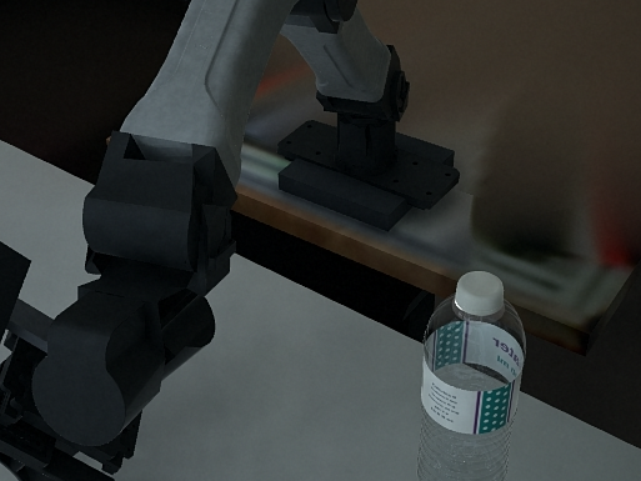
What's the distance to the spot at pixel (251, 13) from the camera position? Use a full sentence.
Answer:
From the viewpoint of this photo, the spot at pixel (251, 13) is 59.2 cm away.
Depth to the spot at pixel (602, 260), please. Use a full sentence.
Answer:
The camera's distance to the spot at pixel (602, 260) comes out to 94.7 cm.
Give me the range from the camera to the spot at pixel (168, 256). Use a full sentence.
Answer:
Judging by eye, the spot at pixel (168, 256) is 54.0 cm from the camera.
